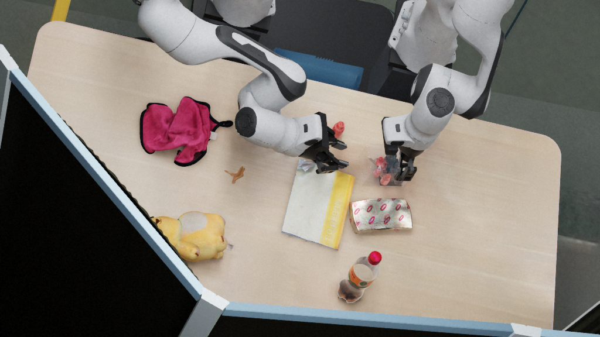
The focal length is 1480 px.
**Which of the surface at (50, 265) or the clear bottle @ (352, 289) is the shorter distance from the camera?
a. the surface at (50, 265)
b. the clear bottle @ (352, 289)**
a. the surface at (50, 265)

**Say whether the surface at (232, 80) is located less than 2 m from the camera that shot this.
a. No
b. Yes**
a. No

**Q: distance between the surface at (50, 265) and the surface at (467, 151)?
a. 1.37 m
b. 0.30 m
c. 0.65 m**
a. 1.37 m

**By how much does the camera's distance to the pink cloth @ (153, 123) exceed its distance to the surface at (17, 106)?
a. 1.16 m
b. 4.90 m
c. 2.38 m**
a. 1.16 m

